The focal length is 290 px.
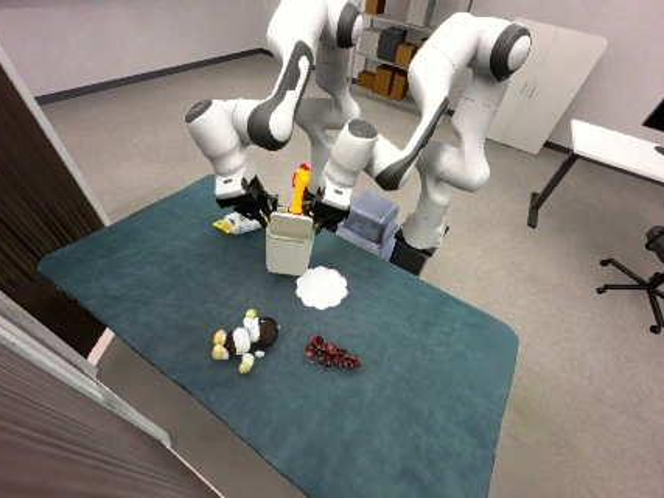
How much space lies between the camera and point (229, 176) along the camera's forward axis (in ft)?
2.262

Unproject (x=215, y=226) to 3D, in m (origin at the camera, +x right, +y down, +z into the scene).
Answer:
(-0.437, -0.086, 1.139)

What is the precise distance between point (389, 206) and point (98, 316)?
42.89 inches

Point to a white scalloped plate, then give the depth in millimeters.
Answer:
(316,280), 978 millimeters

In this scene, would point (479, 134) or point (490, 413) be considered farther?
point (479, 134)

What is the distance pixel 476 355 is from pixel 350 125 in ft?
2.462

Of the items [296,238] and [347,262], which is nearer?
[296,238]

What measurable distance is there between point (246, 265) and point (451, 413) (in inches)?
30.20

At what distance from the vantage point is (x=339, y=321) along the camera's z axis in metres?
0.900

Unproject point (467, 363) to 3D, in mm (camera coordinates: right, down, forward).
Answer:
(405, 340, 834)

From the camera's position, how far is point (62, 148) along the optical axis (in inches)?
45.40

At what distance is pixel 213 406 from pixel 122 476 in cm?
28.9

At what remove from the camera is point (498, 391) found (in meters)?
0.784

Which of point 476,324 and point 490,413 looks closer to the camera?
point 490,413

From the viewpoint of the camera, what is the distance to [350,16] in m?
0.741

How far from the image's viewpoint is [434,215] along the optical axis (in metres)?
1.016

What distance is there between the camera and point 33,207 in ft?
3.559

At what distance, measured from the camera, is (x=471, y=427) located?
72.0cm

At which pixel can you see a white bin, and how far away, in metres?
[294, 241], 0.828 metres
